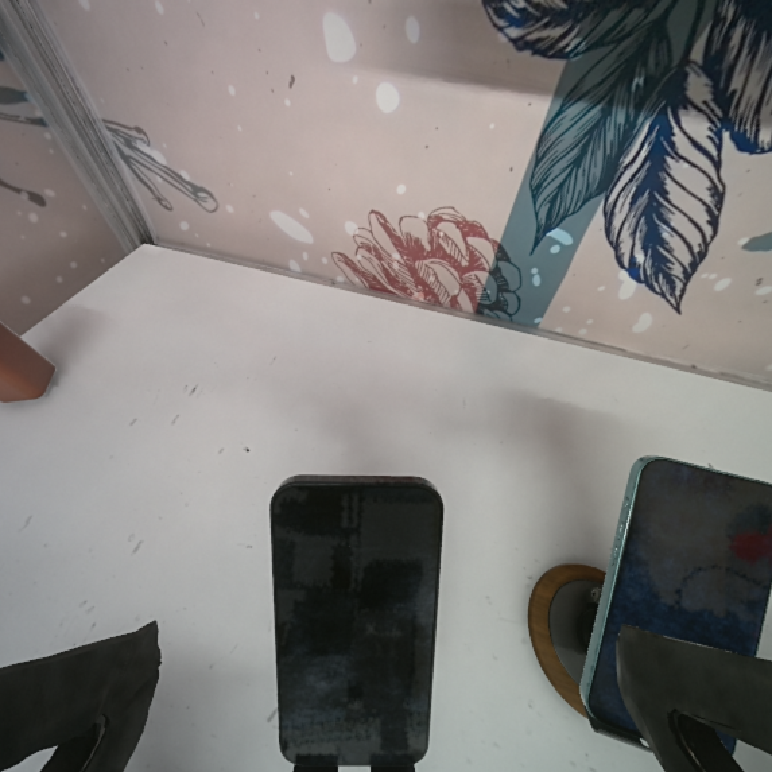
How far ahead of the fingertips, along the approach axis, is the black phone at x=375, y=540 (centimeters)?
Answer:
about 7.0 centimeters
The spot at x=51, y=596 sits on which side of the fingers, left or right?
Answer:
left
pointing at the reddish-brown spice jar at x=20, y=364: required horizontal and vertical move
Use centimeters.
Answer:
34.3 centimeters left; 10.8 centimeters up
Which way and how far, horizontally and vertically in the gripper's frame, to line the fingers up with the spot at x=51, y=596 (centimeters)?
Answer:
24.1 centimeters left; 7.6 centimeters down
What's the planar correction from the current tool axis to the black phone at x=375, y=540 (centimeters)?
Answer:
0.2 centimeters left; 0.1 centimeters up
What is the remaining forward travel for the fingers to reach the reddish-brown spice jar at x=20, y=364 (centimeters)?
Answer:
about 23.9 centimeters
